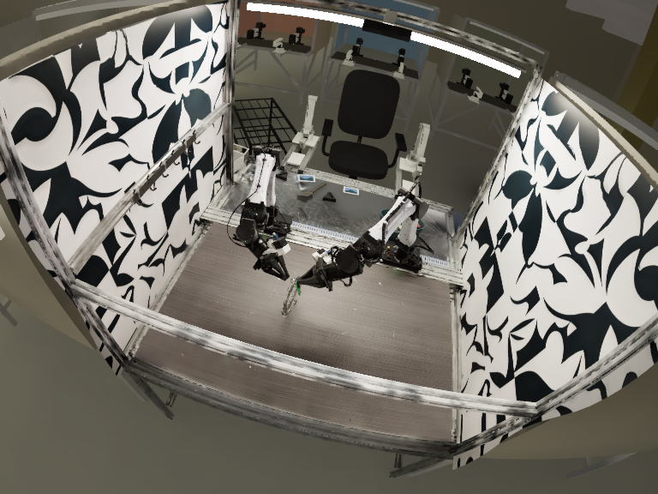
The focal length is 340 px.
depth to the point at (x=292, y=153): 1.92 m
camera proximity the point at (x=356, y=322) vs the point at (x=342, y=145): the point at (x=356, y=322)
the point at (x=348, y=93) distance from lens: 2.51 m
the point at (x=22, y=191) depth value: 0.46 m
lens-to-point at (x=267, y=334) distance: 1.14 m
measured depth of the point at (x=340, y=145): 2.73 m
